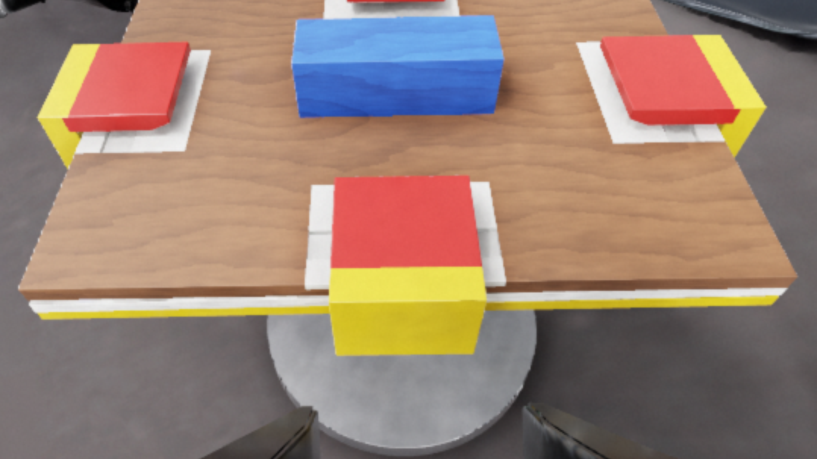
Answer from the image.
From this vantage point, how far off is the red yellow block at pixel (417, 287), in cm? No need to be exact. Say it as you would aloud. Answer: Ten centimetres.
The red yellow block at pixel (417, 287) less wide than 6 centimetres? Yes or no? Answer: Yes.
